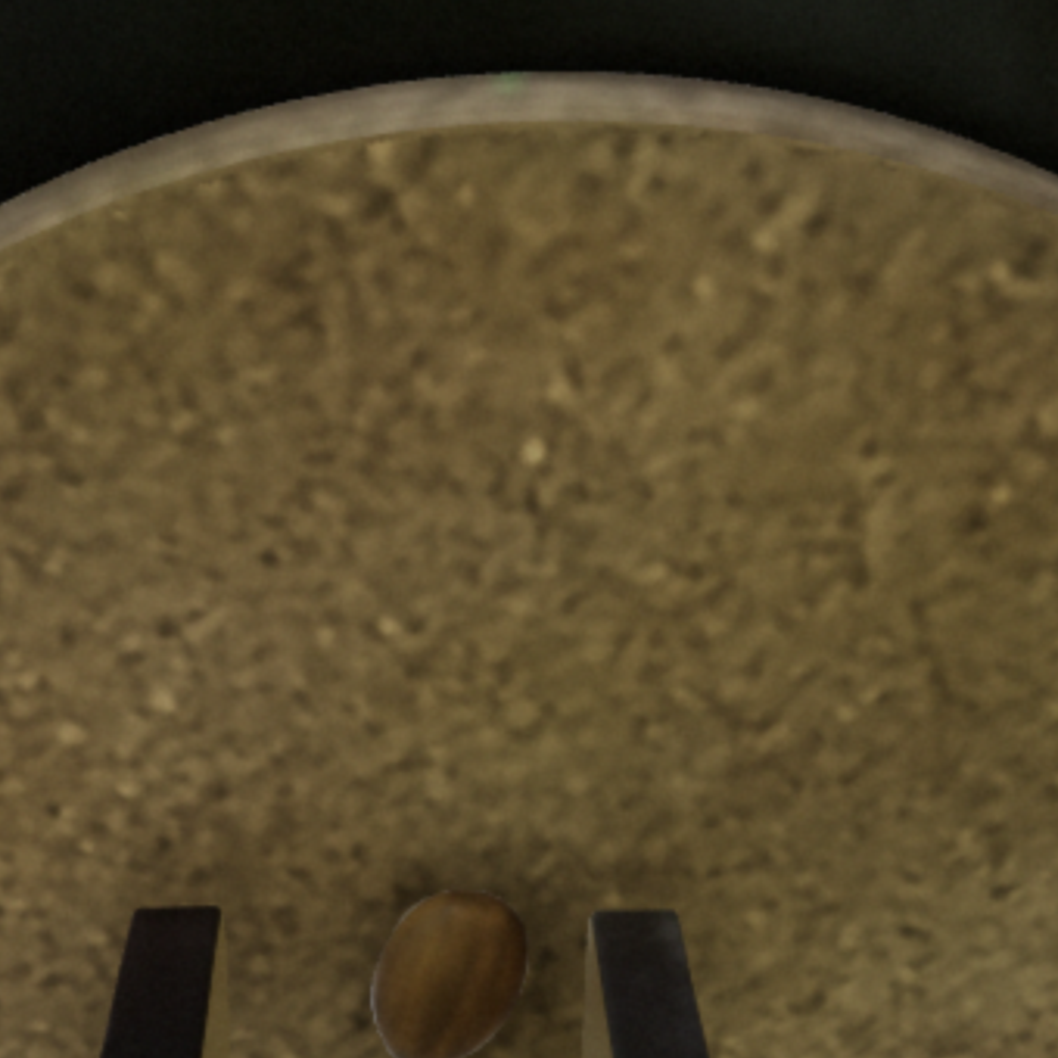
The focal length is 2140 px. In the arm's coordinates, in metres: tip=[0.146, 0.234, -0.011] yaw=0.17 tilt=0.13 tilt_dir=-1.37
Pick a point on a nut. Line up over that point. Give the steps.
Nut: at (421, 1006)
Going straight down, the gripper lands at: (400, 889)
Gap right in the picture ≈ 0.002 m
Gap up in the picture ≈ -0.007 m
Picture right, in the arm's axes = (cos(yaw), sin(yaw)) = (cos(0.17), sin(0.17)) = (0.986, 0.169)
Picture up, in the arm's axes = (-sin(yaw), cos(yaw)) = (-0.169, 0.986)
Move = gap right × picture right + gap up × picture up = 0.002 × (0.986, 0.169) + (-0.007) × (-0.169, 0.986) = (0.003, -0.007) m
New position = tip + move = (0.146, 0.234) + (0.003, -0.007) = (0.149, 0.227) m
Distance to move = √(0.003² + (-0.007)²) = 0.008 m
Lined up before moving (within 0.02 m)? 0.008 < 0.02, so yes
